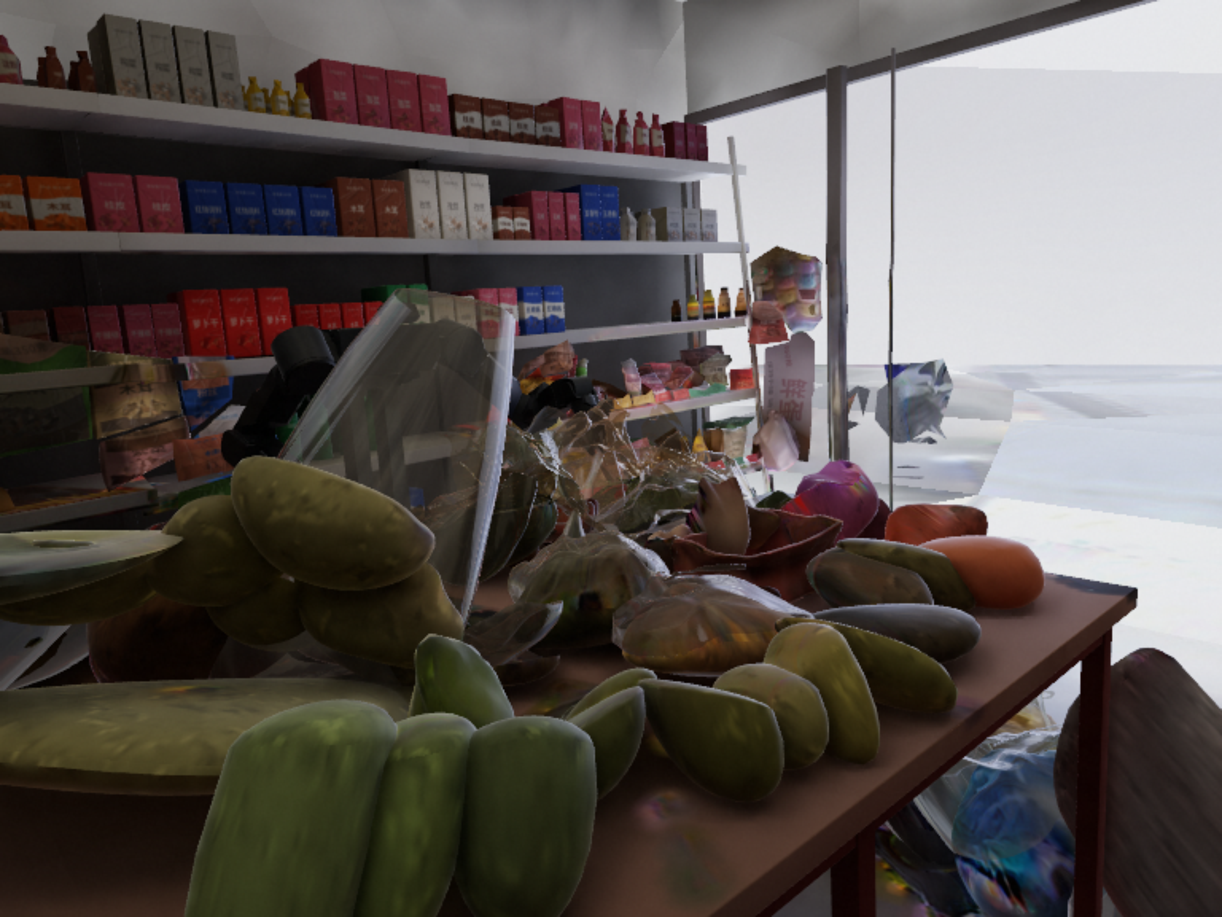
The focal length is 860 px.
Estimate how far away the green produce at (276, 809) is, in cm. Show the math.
True size ≈ 12.6 cm
Endpoints: (215, 794), (370, 832)
Size in pixels = √((370 - 215)² + (832 - 794)²) = 160 px
Distance from the camera = focal length · true size / size in pixels = 860 · 12.6 / 160 = 67.7 cm
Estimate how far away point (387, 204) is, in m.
2.999
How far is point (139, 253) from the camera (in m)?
2.751
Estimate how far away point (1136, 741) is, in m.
1.464
